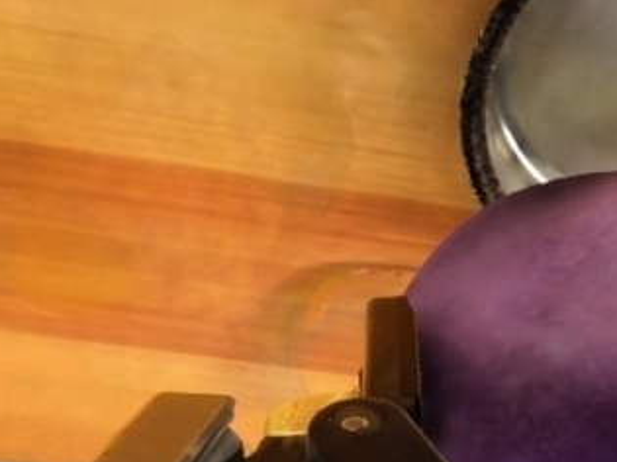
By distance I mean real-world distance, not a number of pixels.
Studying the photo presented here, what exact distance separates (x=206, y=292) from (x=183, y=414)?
6.89 inches

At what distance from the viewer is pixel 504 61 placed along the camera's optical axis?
244mm

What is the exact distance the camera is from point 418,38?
24.4 centimetres

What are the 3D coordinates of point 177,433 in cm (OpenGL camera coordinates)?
(-1.3, -2.1, -11.0)

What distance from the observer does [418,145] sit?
0.260 meters

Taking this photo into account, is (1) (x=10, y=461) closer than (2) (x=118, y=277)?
No

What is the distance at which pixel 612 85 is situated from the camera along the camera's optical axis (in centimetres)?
24.5

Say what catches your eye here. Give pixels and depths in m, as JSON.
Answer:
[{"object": "small pot", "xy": [586, 75], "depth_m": 0.244}]

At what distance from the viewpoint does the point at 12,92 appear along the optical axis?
0.260 m

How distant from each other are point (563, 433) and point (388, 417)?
28 mm

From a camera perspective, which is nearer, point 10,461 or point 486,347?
point 486,347

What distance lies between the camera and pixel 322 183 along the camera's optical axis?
10.53 inches

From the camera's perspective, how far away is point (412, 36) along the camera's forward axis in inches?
9.61

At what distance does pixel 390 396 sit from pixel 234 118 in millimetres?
142

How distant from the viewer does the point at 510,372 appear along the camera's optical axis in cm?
13.6

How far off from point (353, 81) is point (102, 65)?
0.058m

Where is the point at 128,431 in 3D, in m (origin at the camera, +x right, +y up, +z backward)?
(-0.018, -0.021, -0.111)
